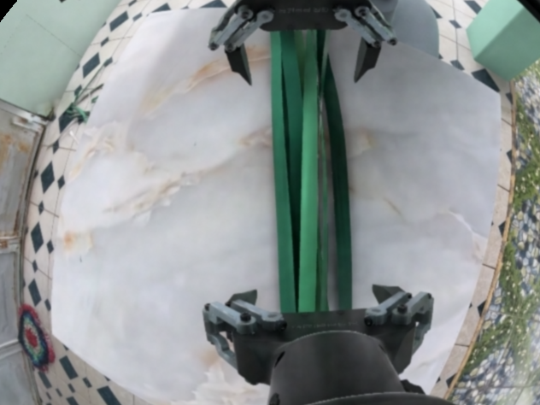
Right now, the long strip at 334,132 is 6.3 inches from the gripper tips.
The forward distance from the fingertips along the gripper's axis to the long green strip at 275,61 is 1.3 inches.
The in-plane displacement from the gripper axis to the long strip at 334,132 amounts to 0.9 inches right and 6.1 inches up.
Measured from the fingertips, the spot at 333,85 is 8.5 inches away.
